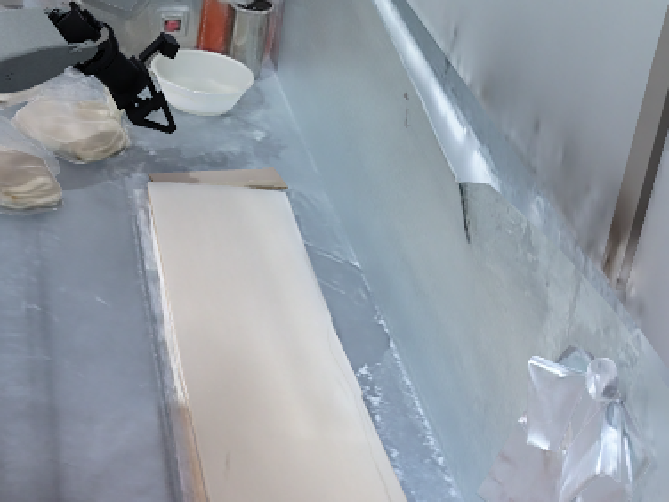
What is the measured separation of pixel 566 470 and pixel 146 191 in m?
1.053

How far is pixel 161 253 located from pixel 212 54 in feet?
2.520

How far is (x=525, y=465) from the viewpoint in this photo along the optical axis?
4.780 feet

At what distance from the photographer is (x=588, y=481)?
1.291 m

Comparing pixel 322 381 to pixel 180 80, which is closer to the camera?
pixel 322 381

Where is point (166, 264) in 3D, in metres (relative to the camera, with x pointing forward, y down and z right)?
(1.998, 0.020, -0.249)

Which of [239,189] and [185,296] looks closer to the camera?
[185,296]

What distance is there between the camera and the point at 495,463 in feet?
4.889

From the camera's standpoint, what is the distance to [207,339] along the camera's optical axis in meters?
1.849

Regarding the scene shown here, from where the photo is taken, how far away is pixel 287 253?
208.7 cm

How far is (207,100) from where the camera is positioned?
2537 mm

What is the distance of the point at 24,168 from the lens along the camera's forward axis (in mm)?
2203

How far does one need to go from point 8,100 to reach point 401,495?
3.976 feet

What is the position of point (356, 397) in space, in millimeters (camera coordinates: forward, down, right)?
(1792, 194, 29)

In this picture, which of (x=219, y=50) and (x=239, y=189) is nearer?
(x=239, y=189)

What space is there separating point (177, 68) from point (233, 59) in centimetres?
11.4

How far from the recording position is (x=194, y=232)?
209.4 centimetres
